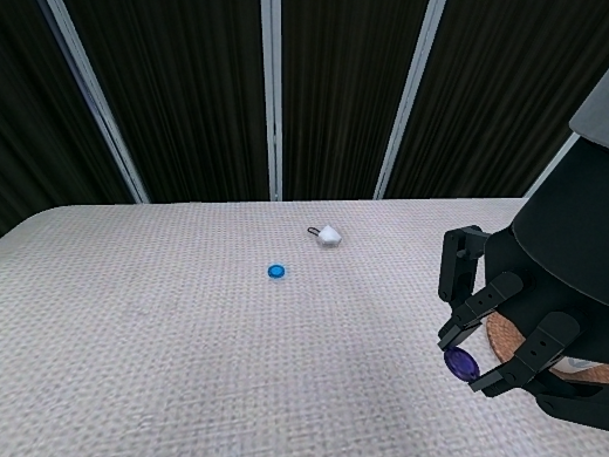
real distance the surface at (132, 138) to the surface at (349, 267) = 90.6 cm
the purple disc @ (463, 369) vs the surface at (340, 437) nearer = the purple disc @ (463, 369)
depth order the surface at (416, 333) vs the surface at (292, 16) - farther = the surface at (292, 16)
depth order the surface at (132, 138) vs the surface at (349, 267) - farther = the surface at (132, 138)
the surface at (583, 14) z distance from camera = 60.8 cm
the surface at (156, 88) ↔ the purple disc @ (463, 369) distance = 101.3 cm
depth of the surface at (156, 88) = 77.7 cm
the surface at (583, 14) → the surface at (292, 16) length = 75.9 cm
